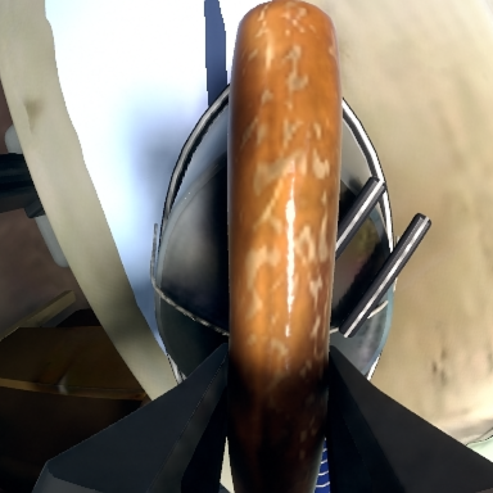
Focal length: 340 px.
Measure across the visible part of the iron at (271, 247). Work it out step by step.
Actual span ≈ 10.2 cm
Edges: (164, 207), (394, 294)
Span in the image = √((394 − 164)² + (294 − 207)²) = 246 px
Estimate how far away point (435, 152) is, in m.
0.189
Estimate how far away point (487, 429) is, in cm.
24.1
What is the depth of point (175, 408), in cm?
6.3
